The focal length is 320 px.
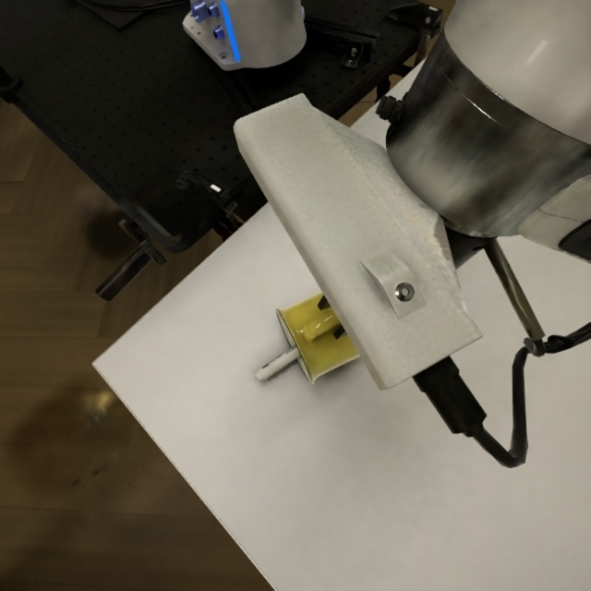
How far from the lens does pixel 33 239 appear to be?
138.4 centimetres

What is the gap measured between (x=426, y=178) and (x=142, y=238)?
40.0 cm

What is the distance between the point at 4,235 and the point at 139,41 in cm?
127.0

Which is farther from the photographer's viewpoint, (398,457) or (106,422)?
(106,422)

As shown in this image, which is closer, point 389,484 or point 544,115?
point 544,115

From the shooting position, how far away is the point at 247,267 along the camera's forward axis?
470mm

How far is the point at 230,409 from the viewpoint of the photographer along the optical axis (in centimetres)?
40.1

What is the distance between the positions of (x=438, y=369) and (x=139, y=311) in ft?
4.260

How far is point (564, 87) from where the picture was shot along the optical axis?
95mm

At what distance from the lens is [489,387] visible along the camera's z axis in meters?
0.391

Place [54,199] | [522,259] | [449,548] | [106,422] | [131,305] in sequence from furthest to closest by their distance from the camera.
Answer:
[54,199]
[131,305]
[106,422]
[522,259]
[449,548]

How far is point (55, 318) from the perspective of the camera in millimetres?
1248

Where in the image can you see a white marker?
(272,366)

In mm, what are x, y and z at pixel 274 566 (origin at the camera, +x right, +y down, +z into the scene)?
(-22, 289, 342)

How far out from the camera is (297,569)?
1.114 ft

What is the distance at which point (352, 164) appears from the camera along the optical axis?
134 millimetres

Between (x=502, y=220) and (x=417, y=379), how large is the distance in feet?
0.256

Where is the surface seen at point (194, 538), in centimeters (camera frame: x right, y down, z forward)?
(-30.4, 73.2, 96.6)
